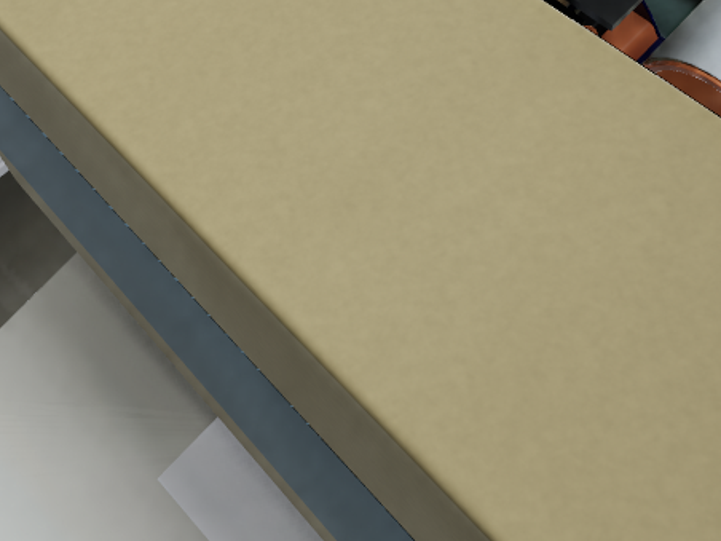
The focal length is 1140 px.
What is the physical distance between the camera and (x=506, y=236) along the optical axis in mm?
284

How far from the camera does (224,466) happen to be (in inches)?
27.34

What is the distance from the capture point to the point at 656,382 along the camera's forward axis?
26.3cm

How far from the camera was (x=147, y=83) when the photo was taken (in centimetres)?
32.2

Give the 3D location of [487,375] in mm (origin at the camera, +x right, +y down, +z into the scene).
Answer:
(28, 24, 268)

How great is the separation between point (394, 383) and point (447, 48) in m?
0.099

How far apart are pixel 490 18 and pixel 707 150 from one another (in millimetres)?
68

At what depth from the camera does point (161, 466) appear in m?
0.701

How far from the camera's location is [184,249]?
33.5 centimetres

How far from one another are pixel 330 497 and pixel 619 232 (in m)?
0.215

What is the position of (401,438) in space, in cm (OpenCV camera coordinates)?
(0.9, 3.8, 26.3)

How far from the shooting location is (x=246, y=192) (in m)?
0.300

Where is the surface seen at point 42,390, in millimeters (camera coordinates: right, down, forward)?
(-210, 80, 739)

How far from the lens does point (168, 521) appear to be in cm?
68.6

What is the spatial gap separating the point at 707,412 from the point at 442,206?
3.03 inches

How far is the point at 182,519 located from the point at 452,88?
0.446 meters

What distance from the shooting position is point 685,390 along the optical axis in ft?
0.857
